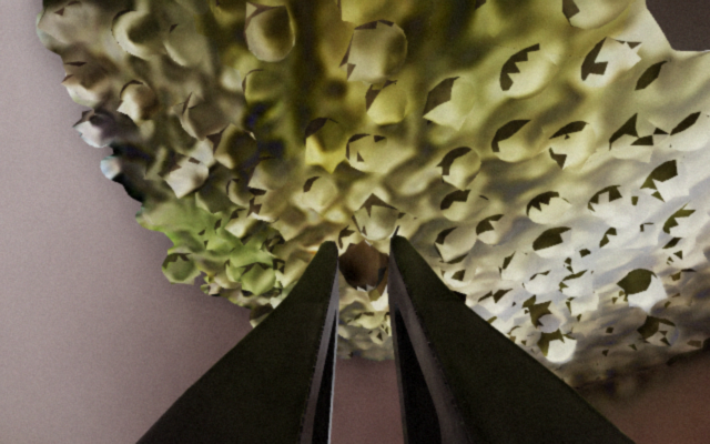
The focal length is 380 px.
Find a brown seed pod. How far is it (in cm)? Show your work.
Pixel: (362, 260)
Edges: (344, 253), (382, 280)
Size in the image = sqrt((382 - 344)^2 + (280 - 253)^2) = 47 px
Physical size ≈ 1.2 cm
Distance = focal length * physical size / size in the image = 380 * 1.2 / 47 = 9.7 cm
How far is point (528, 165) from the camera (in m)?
0.119
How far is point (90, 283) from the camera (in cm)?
16.7
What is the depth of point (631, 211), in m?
0.126
